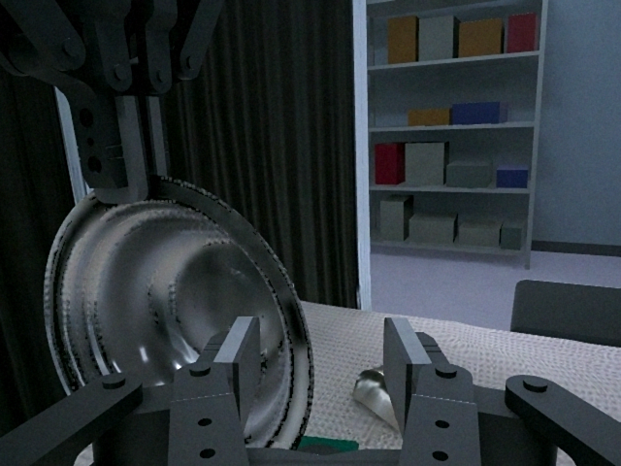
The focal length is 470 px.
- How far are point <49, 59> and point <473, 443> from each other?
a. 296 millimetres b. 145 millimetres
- b.
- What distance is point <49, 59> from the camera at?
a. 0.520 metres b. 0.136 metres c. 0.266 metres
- b.
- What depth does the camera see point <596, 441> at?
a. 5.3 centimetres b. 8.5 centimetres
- b.
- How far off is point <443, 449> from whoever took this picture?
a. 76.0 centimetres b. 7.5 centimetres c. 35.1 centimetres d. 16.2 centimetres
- b.
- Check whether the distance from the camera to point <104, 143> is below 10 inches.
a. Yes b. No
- a.
